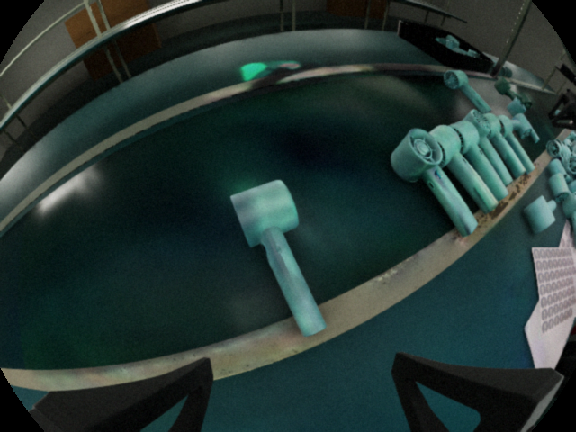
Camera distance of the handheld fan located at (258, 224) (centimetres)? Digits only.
20
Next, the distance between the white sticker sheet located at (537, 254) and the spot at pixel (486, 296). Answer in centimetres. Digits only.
18
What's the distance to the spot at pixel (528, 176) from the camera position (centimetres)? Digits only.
29
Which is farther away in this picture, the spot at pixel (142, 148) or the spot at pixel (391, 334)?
spot at pixel (142, 148)
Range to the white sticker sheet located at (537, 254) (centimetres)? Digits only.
21
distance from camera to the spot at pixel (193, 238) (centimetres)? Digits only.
24
